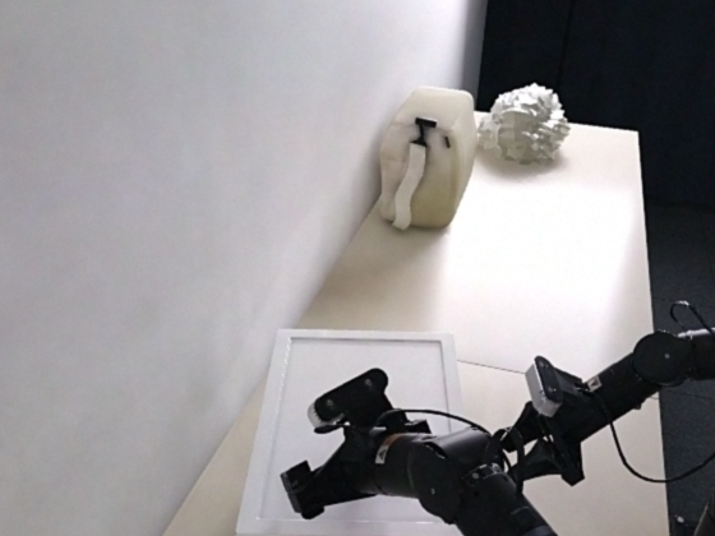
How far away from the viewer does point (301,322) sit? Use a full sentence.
From the lens, point (301,322) is about 4.6 feet away.
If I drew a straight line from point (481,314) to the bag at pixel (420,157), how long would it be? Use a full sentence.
The estimated distance from the bag at pixel (420,157) to point (481,314) is 1.4 feet.
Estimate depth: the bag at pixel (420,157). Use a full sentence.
The range from the camera to the bag at pixel (420,157) is 5.4 feet.
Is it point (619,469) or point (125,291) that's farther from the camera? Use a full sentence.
Between point (619,469) and point (125,291), the greater distance from the camera belongs to point (619,469).
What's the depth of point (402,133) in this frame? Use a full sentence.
By my estimate, point (402,133) is 5.5 feet from the camera.
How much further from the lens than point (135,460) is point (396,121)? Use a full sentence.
With point (135,460) set to zero depth, point (396,121) sits at 2.6 feet.
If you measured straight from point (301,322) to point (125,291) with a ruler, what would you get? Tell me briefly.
Straight-line distance, point (301,322) to point (125,291): 2.1 feet.
